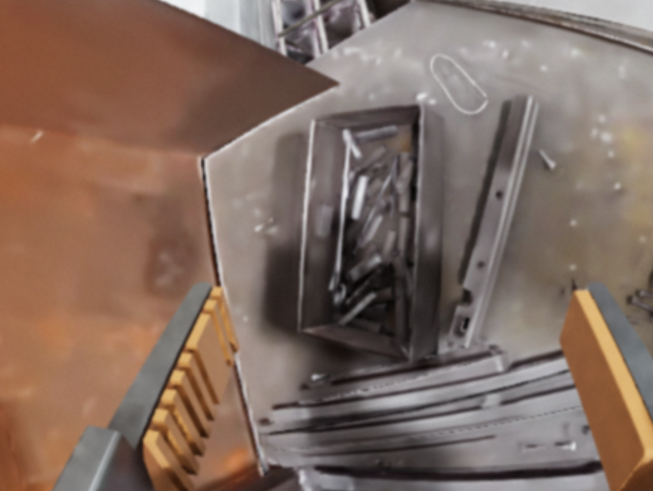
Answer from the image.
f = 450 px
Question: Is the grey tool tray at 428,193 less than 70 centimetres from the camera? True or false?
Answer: true

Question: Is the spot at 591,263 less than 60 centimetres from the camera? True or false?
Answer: true

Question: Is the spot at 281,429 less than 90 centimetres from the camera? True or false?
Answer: true

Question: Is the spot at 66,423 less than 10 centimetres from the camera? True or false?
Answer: false

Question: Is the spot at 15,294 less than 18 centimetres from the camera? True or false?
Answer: false

